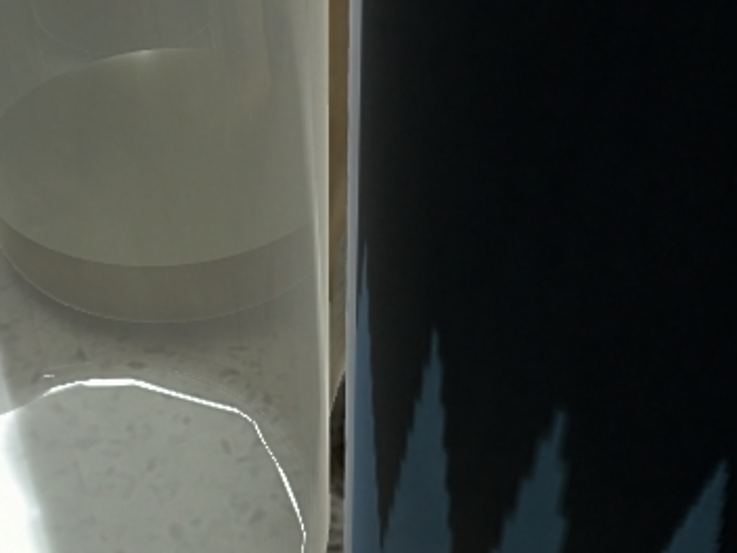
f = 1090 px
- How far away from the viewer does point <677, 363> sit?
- 88 millimetres
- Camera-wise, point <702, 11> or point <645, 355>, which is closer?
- Point <702, 11>
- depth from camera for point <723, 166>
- 75 millimetres
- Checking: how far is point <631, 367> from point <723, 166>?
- 22 millimetres
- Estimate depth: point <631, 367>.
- 90 millimetres
